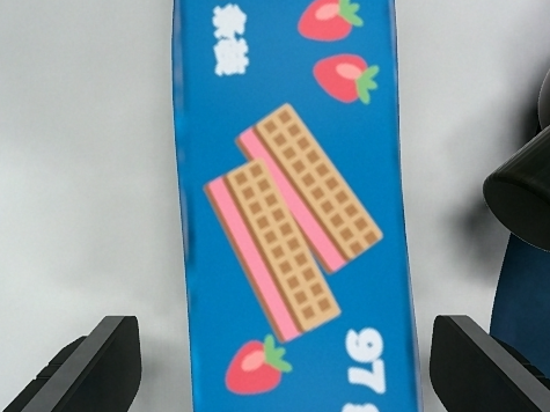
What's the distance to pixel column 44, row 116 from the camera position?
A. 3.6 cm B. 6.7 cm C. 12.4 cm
C. 12.4 cm
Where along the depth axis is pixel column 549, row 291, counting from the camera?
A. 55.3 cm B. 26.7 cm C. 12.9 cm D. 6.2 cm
C. 12.9 cm
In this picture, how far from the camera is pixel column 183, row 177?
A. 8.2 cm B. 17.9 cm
A. 8.2 cm
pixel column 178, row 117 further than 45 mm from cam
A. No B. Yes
B. Yes
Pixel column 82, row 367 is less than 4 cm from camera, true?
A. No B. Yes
A. No
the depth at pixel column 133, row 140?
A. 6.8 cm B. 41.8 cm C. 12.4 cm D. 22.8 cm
C. 12.4 cm
